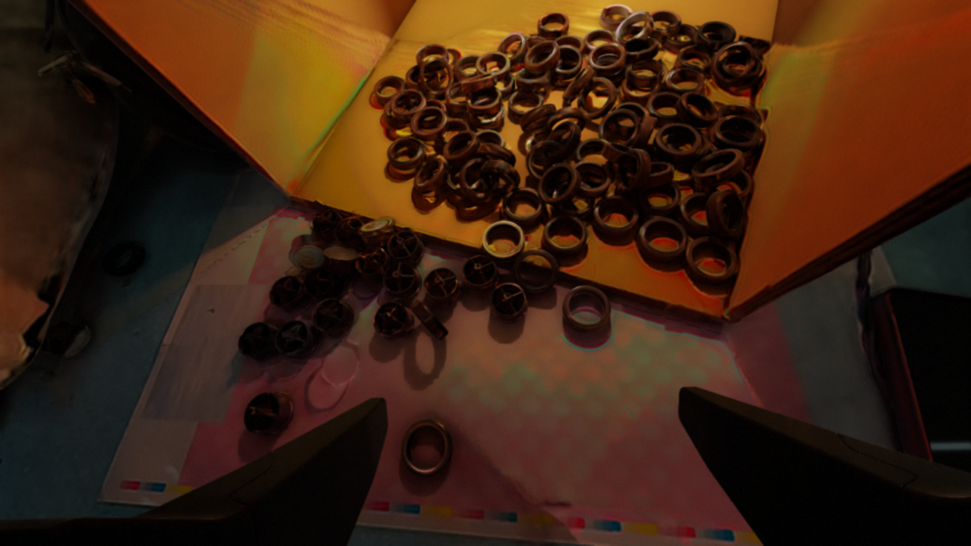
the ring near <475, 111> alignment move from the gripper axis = Left by 0.025 m, up by 0.153 m
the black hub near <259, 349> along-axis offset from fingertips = 0.150 m
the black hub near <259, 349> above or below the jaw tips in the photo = Above
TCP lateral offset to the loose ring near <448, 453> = Left by 0.038 m
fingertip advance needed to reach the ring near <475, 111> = 0.229 m
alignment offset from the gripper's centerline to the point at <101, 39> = Left by 0.285 m, up by 0.182 m
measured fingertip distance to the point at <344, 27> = 0.382 m
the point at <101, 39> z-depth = 0.241 m
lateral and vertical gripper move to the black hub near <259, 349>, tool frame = Left by 0.186 m, down by 0.040 m
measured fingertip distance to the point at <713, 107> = 0.306 m
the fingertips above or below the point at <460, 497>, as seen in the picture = Above
